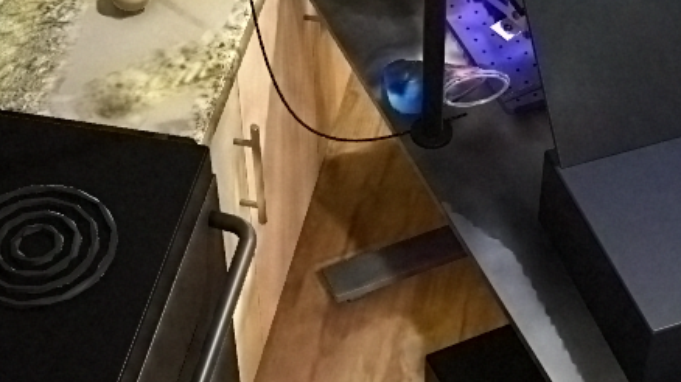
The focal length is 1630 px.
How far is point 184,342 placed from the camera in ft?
6.338

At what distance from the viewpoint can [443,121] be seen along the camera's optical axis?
2.114 meters

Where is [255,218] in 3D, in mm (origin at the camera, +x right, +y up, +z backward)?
(-127, -41, -2457)

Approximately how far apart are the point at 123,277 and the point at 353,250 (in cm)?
117.0

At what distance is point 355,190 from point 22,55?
3.549 ft

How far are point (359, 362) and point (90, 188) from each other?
988 millimetres

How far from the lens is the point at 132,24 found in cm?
209.0

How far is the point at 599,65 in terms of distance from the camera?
1.887 m

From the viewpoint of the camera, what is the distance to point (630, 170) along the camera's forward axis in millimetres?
1886

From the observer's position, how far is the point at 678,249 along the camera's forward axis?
1.805m

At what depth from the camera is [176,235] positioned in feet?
6.038

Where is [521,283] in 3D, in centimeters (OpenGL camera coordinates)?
(21.6, -11.1, -193.9)

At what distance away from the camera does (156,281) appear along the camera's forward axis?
1793 mm

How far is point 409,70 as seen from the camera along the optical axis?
2160 millimetres

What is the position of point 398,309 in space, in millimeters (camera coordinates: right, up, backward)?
(102, -208, -2846)

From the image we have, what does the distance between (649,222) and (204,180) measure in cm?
52.1
